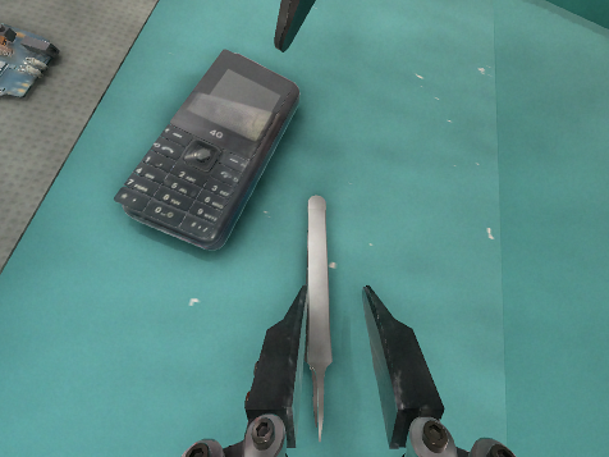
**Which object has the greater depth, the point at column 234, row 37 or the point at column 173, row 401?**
the point at column 234, row 37

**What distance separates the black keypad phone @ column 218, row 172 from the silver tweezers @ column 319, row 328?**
4.1 inches

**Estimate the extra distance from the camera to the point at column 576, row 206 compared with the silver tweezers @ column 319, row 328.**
2.4 inches

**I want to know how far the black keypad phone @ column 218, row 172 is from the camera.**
5.6 inches

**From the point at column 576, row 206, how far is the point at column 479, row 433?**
8.1 inches

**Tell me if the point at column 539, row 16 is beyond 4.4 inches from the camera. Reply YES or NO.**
YES

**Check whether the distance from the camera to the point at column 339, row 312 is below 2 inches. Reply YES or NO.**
NO

